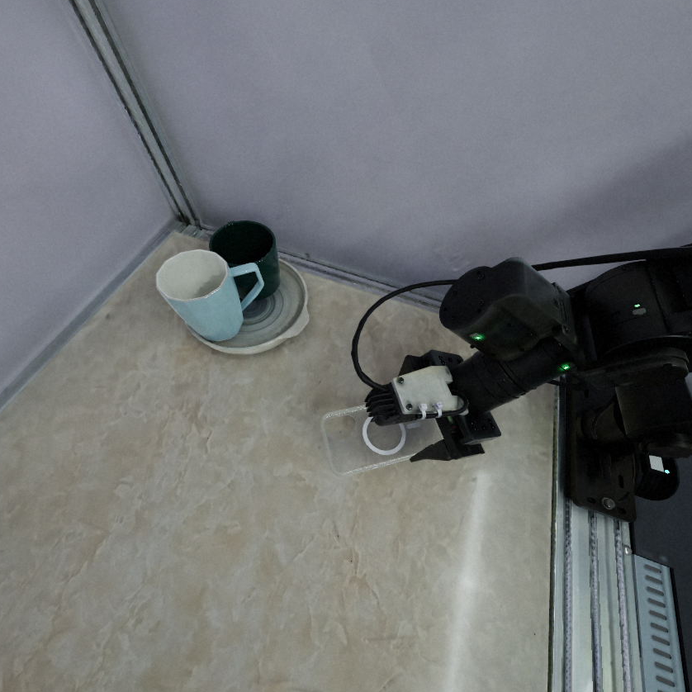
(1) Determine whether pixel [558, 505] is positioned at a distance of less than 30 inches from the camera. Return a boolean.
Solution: true
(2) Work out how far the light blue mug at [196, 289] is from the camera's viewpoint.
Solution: 17.3 inches
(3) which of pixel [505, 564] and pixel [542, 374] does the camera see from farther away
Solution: pixel [505, 564]
